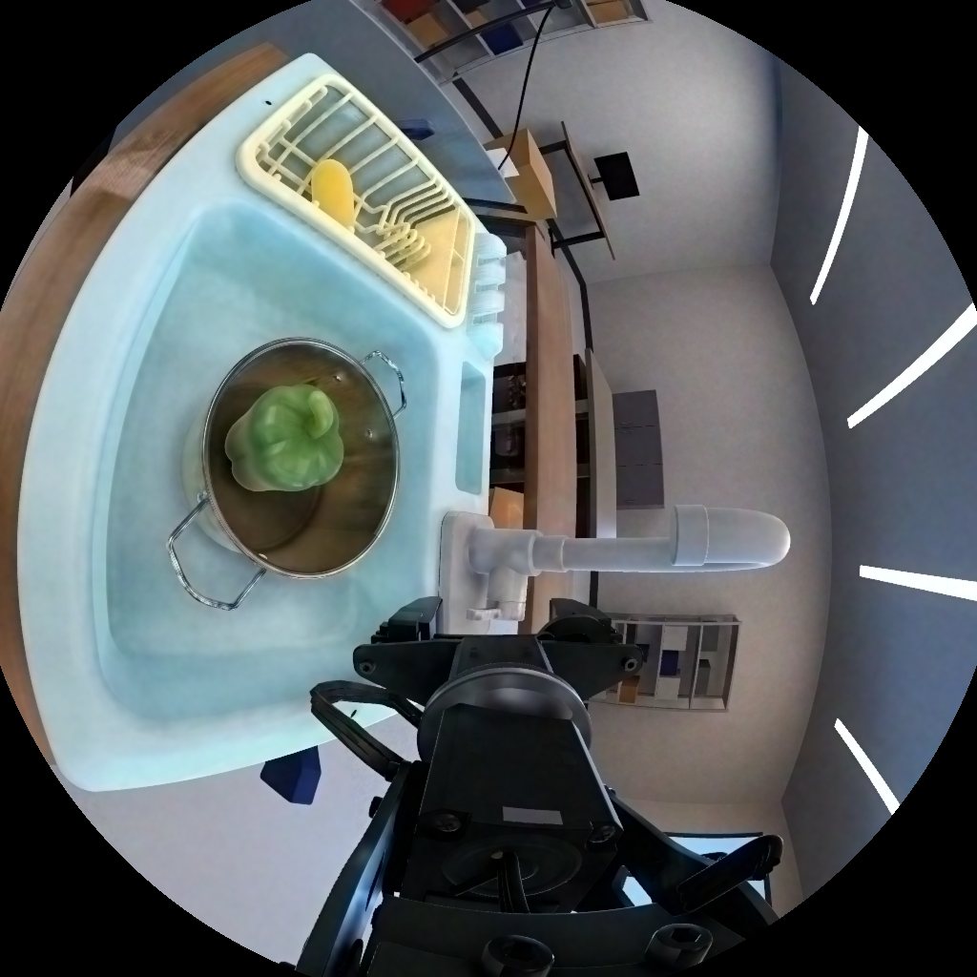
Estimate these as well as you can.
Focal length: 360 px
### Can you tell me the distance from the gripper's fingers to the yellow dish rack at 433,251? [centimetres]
25.3 cm

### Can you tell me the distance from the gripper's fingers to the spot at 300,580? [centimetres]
11.5 cm

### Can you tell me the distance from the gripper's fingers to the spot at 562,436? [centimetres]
31.9 cm

